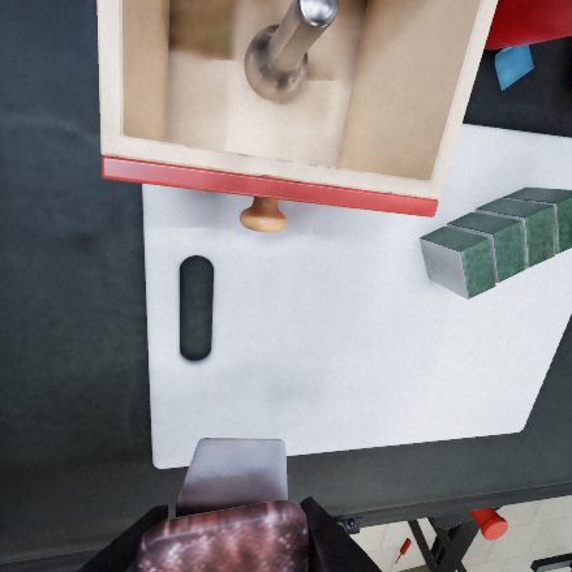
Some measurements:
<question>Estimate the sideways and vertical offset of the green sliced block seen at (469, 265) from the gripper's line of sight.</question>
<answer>right: 13.5 cm, up: 5.8 cm</answer>
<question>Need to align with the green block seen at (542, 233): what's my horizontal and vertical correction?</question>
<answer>right: 18.2 cm, up: 7.7 cm</answer>
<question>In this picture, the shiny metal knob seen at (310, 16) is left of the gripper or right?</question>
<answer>right</answer>
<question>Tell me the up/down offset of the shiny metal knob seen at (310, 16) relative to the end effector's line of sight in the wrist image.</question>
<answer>up: 15.2 cm</answer>
